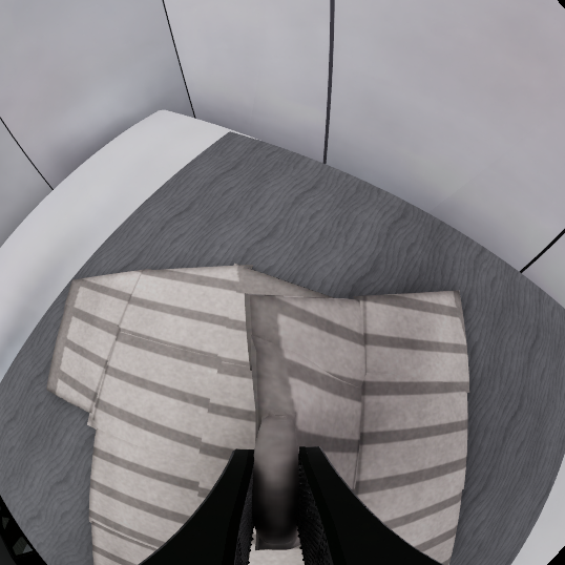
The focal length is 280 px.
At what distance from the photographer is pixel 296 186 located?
23.4cm

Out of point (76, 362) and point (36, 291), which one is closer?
point (76, 362)

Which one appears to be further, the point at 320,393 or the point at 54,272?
the point at 54,272

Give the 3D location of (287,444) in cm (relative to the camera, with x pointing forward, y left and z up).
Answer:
(6.6, -0.2, -4.4)

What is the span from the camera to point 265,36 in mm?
320

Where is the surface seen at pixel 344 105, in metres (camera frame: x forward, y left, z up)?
(0.359, -0.100, 0.273)

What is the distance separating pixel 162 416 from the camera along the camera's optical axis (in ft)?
0.481

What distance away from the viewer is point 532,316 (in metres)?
0.168

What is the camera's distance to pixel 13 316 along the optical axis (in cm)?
29.2

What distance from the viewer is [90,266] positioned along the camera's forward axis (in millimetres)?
205

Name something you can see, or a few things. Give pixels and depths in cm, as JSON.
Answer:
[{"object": "board", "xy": [545, 352], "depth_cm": 15.2}]

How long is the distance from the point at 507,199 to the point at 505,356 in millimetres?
268

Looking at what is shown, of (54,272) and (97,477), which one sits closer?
(97,477)

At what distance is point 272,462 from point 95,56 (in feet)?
2.184

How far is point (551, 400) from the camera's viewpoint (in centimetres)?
13.3

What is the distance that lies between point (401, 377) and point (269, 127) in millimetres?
525

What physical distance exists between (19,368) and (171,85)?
0.648m

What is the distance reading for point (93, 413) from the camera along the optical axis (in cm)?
14.5
